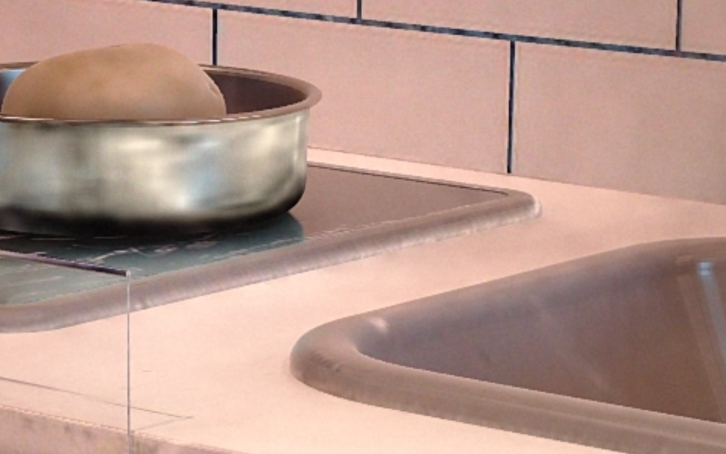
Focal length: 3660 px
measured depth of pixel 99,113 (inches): 32.8
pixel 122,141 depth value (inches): 32.1
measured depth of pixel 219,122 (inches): 32.2
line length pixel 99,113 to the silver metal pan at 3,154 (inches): 1.0
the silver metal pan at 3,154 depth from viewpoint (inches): 32.3
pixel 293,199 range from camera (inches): 33.4
